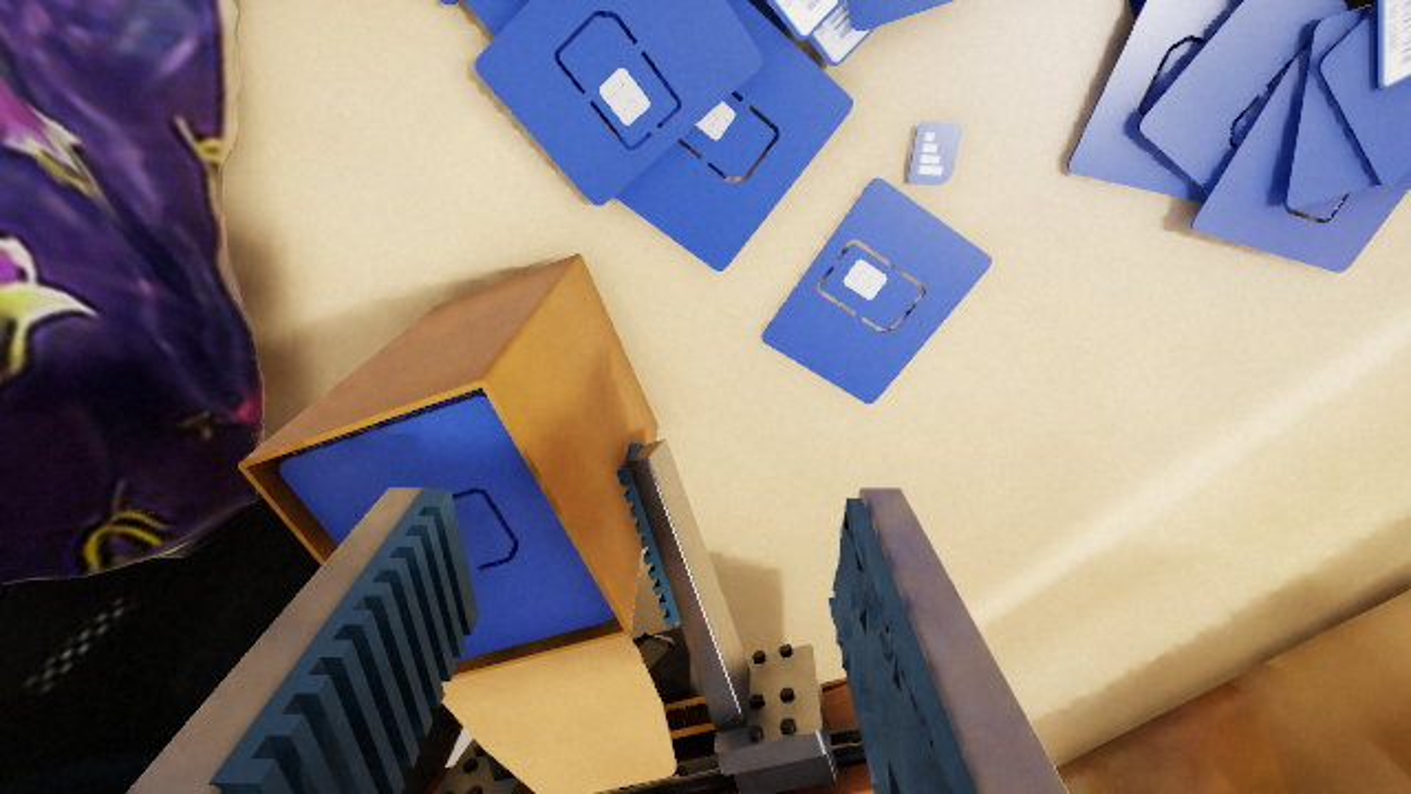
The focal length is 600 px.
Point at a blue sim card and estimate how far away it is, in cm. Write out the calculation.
Pixel: (942, 274)
Edge pixels: (821, 376), (935, 216)
Size in pixels = √((935 − 821)² + (376 − 216)²) = 196 px
Actual size ≈ 5.5 cm
Distance from the camera = focal length × actual size / size in pixels = 600 × 5.5 / 196 = 16.8 cm
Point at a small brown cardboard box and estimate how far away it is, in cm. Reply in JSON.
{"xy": [558, 744], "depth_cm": 13.7}
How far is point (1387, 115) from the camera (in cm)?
14.7
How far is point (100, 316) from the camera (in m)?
0.152
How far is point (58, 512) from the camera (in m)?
0.145
